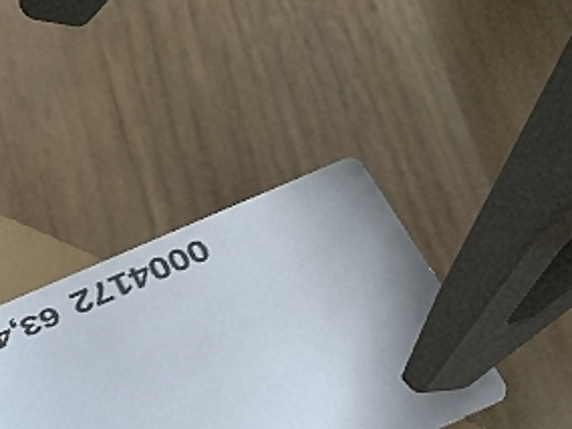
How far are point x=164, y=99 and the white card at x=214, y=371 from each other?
Approximately 14.8 centimeters
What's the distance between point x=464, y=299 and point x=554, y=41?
Approximately 21.8 centimeters
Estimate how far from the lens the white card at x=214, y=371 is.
Approximately 29.4 centimeters
